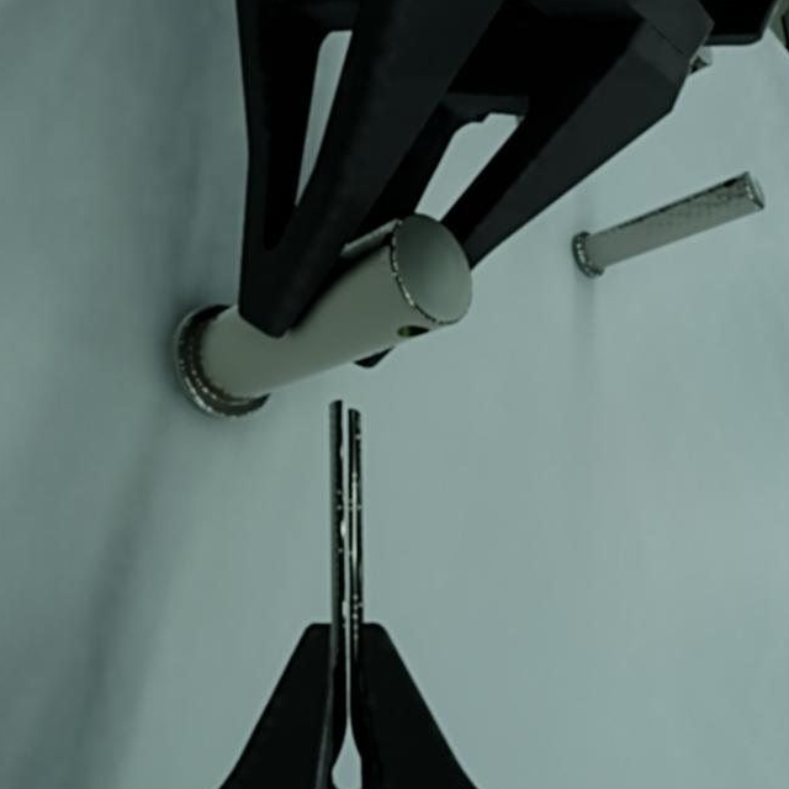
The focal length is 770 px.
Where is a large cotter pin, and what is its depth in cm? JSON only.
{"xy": [335, 493], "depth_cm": 11.2}
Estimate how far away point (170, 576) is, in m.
0.155
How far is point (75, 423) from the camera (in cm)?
15.2
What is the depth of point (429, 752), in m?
0.070
